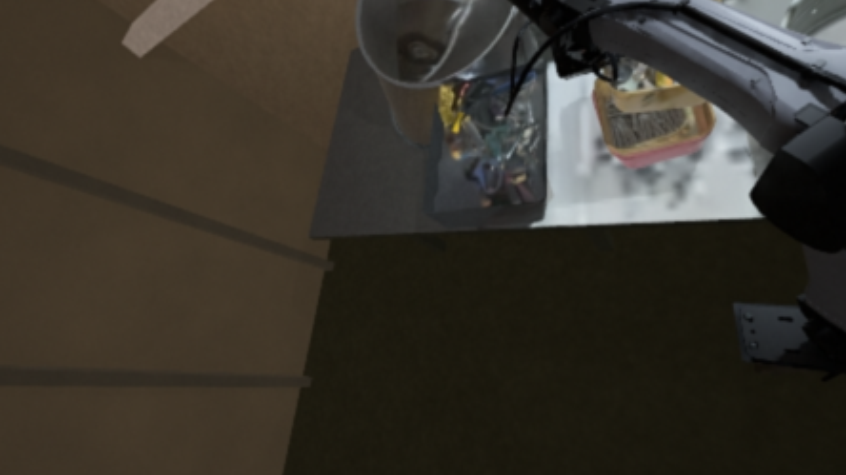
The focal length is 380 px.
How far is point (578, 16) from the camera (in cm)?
34.6
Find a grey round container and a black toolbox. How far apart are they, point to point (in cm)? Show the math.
Grey round container: pixel (412, 16), depth: about 94.2 cm
Black toolbox: pixel (448, 199), depth: about 86.1 cm
Gap across the image: about 46.1 cm
Depth gap = 94.2 - 86.1 = 8.1 cm
Total distance = sqrt(gap across the image^2 + depth gap^2) = sqrt(46.1^2 + 8.1^2) = 46.8 cm
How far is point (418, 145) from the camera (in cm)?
104.0
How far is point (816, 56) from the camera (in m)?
0.239
